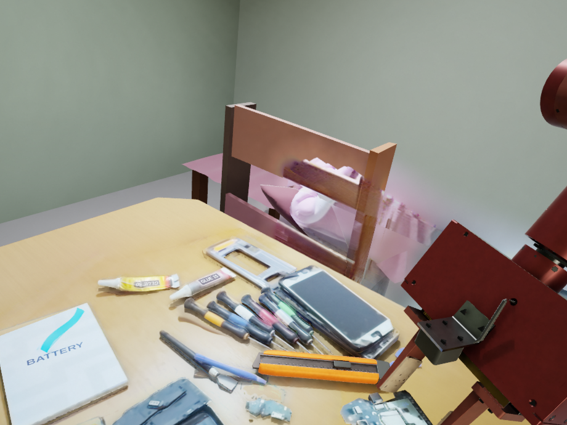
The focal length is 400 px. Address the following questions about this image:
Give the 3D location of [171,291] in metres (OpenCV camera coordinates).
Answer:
(-0.157, 0.110, 0.559)

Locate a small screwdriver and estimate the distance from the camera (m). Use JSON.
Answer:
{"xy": [254, 305], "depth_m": 0.537}

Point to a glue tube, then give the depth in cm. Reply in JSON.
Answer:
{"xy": [214, 278], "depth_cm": 57.6}

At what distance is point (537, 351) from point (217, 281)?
0.413 meters

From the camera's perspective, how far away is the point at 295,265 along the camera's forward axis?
2.131 feet

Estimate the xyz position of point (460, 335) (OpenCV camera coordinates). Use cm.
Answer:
(12.7, 8.9, 28.3)

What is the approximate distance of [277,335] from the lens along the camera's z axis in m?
0.507

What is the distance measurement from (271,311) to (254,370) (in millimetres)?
103

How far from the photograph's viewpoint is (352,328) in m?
0.504

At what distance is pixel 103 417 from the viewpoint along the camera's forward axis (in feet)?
1.263

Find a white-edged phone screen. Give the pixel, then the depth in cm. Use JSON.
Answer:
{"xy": [342, 315], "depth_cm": 52.3}

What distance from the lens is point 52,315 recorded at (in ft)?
1.616

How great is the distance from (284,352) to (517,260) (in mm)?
271

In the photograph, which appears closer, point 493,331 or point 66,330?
point 493,331

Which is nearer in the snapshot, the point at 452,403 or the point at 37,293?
the point at 452,403

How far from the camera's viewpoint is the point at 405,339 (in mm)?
530

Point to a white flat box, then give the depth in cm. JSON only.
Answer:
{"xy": [48, 385], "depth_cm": 40.0}

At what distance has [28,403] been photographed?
0.381 meters

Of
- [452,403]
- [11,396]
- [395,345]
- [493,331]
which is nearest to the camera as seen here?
[493,331]

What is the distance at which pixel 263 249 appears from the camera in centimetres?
68.0
